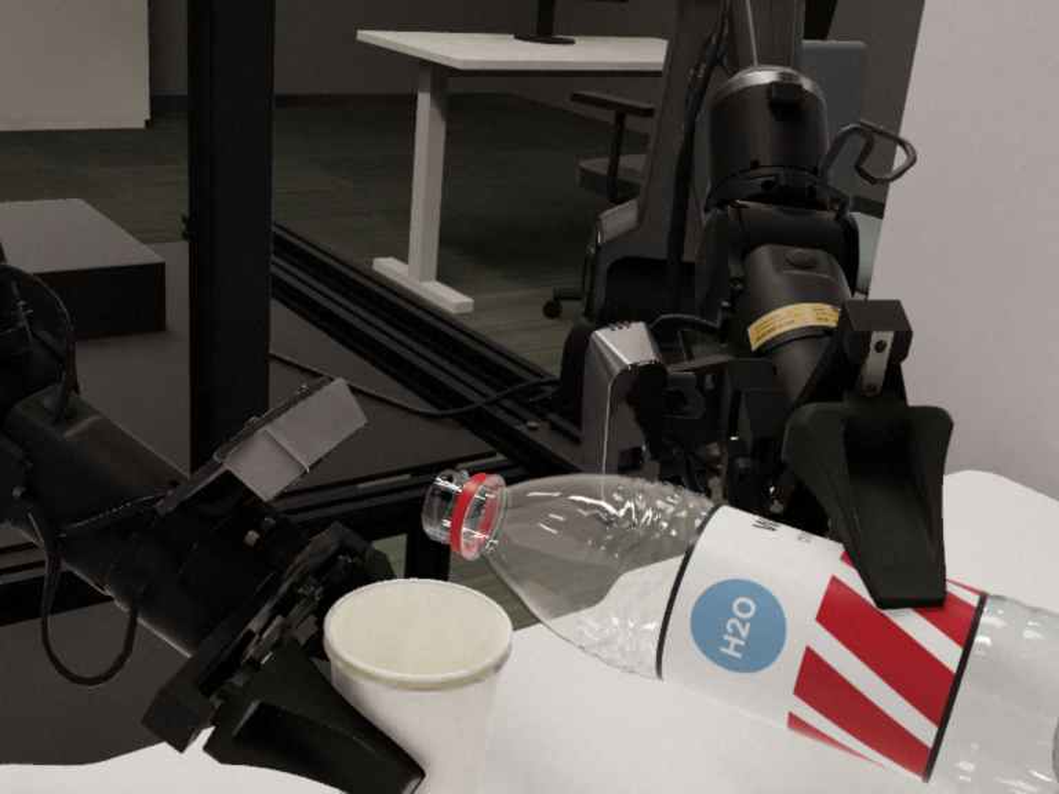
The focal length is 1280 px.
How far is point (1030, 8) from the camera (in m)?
1.02
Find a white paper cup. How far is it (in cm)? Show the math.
Location: (407, 678)
Opposite edges: (331, 664), (494, 702)
Size in the image = √((494 − 331)² + (702 − 664)²) = 167 px
Real size ≈ 6.5 cm
Depth = focal length × real size ÷ size in the image = 1280 × 6.5 ÷ 167 = 49.8 cm
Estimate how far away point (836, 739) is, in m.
0.40
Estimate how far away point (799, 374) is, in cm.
48.3
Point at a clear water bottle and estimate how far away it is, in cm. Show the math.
Location: (924, 702)
Opposite edges: (722, 704), (783, 524)
Size in the image = √((783 − 722)² + (704 − 524)²) = 190 px
Real size ≈ 6.1 cm
Depth = focal length × real size ÷ size in the image = 1280 × 6.1 ÷ 190 = 41.1 cm
